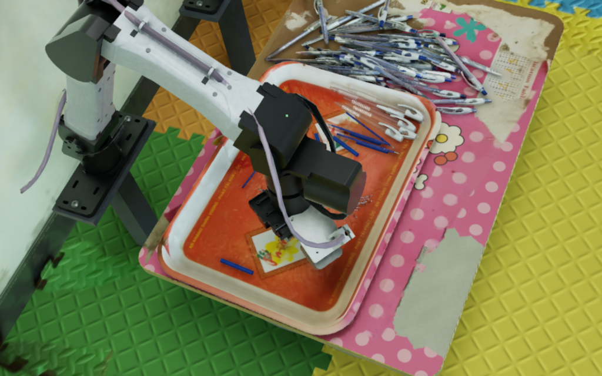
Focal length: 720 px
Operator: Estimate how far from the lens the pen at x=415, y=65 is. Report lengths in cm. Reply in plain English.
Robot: The range from the camera to the pen at x=415, y=65 is 124.0 cm.
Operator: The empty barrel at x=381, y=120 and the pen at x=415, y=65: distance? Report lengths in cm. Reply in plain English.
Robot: Measured in 3D, the distance from the empty barrel at x=381, y=120 to the pen at x=415, y=65 is 13.2 cm.
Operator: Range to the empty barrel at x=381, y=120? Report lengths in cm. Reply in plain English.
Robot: The empty barrel at x=381, y=120 appears at a camera distance of 118.1 cm.
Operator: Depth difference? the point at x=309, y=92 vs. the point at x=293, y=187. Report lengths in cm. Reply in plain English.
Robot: The depth of the point at x=309, y=92 exceeds that of the point at x=293, y=187 by 35.0 cm.
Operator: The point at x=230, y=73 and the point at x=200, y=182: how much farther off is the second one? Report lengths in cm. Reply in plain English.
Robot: The difference in camera distance, the point at x=200, y=182 minus the point at x=230, y=73, is 33.2 cm.
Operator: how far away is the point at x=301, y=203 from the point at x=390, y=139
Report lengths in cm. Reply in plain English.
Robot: The segment joining the point at x=390, y=139 and the point at x=301, y=203 has a length of 29.4 cm.
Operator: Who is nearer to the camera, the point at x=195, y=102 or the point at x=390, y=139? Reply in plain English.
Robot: Of the point at x=195, y=102 and the point at x=390, y=139, the camera is closer to the point at x=195, y=102.
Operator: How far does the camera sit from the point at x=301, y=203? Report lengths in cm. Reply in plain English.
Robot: In this image, the depth of the point at x=301, y=203 is roughly 93.2 cm.
